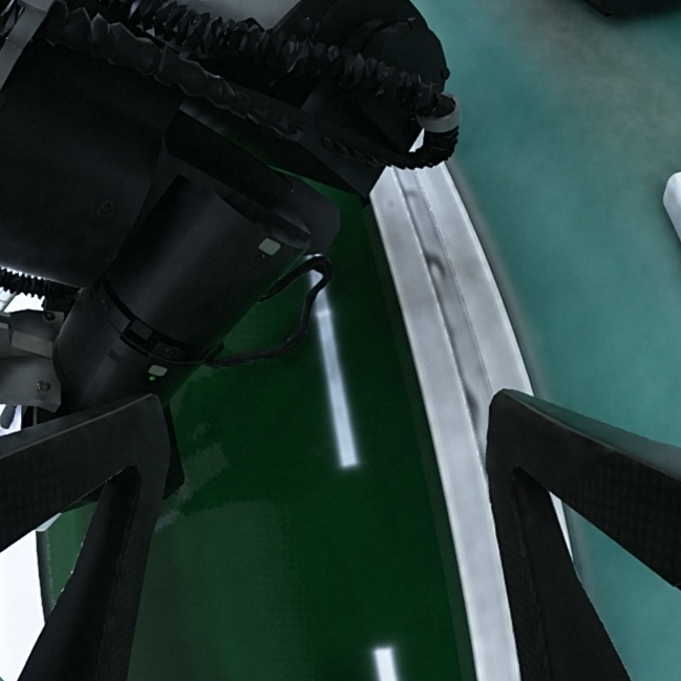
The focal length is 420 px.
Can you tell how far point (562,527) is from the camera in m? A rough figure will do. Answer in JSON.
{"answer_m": 0.12}
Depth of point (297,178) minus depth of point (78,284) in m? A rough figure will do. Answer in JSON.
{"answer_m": 0.04}
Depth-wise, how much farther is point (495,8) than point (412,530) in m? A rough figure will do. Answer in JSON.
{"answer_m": 0.05}
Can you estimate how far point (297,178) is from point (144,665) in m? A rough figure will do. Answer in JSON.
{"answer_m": 0.28}
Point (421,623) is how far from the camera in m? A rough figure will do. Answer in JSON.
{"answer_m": 0.13}
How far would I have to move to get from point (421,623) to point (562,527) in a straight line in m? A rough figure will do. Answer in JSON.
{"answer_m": 0.06}
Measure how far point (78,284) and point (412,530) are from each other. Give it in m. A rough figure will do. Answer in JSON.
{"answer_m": 0.14}
